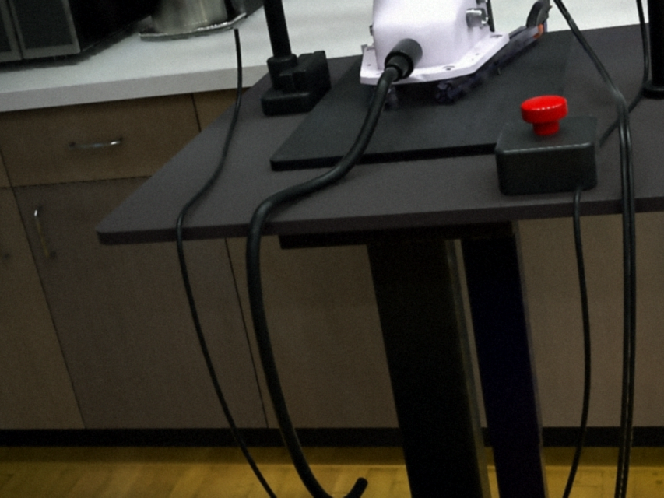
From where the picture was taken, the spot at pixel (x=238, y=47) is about 1.40 m away.
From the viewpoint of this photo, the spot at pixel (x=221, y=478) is 2.30 m away.
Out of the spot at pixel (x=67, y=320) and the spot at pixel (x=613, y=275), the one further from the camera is the spot at pixel (x=67, y=320).
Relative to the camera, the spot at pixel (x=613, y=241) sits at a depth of 1.90 m.
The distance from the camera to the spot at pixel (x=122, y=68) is 2.05 m.
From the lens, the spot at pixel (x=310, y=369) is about 2.17 m away.
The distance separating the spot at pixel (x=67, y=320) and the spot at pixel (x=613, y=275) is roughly 1.11 m.
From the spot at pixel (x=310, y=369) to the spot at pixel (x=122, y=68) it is 0.68 m.
